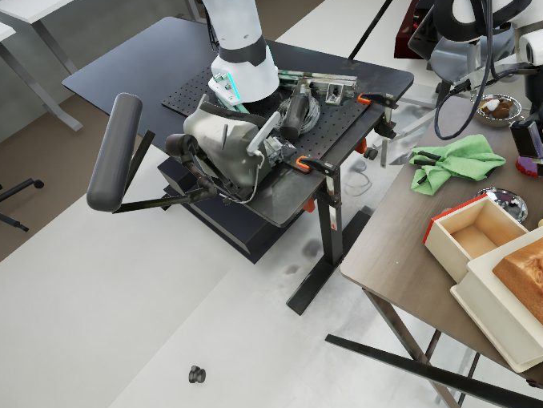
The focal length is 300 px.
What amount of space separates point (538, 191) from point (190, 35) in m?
1.305

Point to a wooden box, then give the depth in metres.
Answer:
(493, 232), 0.558 metres

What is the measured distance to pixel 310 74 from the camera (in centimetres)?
85.0

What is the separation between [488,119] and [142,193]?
182.5 centimetres

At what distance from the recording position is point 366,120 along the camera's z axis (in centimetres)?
77.2

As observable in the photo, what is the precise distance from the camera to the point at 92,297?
1568 mm

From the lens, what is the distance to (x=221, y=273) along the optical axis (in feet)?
4.869

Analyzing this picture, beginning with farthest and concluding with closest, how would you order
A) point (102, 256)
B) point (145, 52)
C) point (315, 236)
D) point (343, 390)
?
point (102, 256) > point (315, 236) > point (145, 52) > point (343, 390)

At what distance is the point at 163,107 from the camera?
3.270 ft

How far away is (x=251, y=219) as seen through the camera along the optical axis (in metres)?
1.301

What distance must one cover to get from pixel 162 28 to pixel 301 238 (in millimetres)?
1160

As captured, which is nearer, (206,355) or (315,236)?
(206,355)

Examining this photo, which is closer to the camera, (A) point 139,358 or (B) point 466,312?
(B) point 466,312

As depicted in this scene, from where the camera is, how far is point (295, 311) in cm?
126.9

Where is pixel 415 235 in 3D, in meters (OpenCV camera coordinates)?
(0.303, 0.066, 0.630)

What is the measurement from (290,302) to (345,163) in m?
0.851

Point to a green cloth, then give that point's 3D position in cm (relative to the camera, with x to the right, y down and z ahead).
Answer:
(466, 155), at (44.6, -11.0, 68.3)

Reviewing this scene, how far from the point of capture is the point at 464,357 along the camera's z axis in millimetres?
1066

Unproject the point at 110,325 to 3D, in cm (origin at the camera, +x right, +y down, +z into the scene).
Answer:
(-76.9, 57.7, 145.5)
